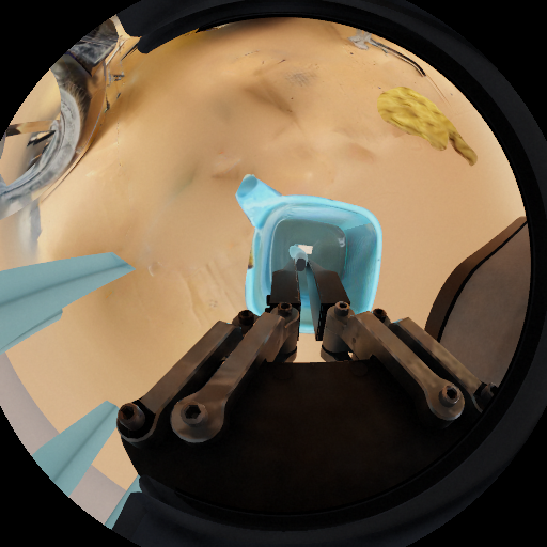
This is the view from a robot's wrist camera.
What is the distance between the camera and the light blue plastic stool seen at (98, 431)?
31.0 cm.
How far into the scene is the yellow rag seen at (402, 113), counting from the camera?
27.0 cm.
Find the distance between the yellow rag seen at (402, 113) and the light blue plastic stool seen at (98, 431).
104.8 cm.
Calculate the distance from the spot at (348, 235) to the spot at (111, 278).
38.5 cm.
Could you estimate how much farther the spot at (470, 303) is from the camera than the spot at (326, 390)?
17.0 cm.
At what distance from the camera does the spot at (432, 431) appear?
2.7 cm.
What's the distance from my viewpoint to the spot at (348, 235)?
26.8 cm.
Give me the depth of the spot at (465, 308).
22.0 cm.
